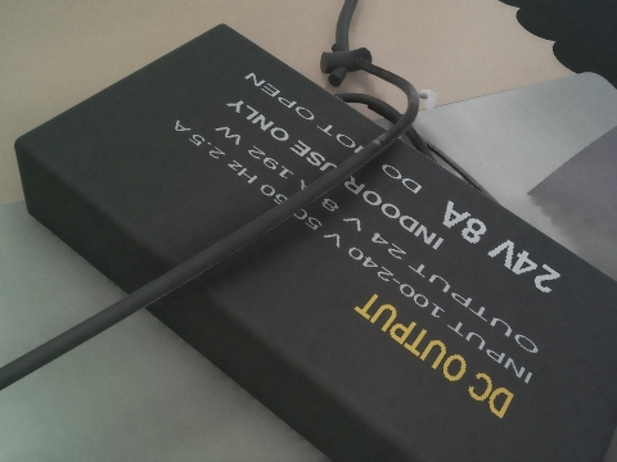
How far into the scene is the spot at pixel x=32, y=104, counting from the camera? Reply in plain English.
Approximately 24 cm.

Quick one: depth of the spot at pixel x=98, y=131? Reply in plain English.
About 18 cm from the camera.

What is the depth value of the spot at pixel x=244, y=254? Reply in plain English.
That's 16 cm.

Can you estimate how far the spot at pixel x=98, y=131 is from the spot at pixel x=32, y=104? Reply in plain English.
8 cm or so.

What's the camera depth reading for the spot at pixel x=489, y=150? Reply in plain English.
It's about 27 cm away.

between the spot at pixel x=88, y=205 and the spot at pixel x=48, y=357 which is further from camera
Reply in plain English.
The spot at pixel x=88, y=205 is deeper.

What depth would a depth sensor at the camera report for the spot at pixel x=0, y=427? Reply in plain English.
Around 16 cm.

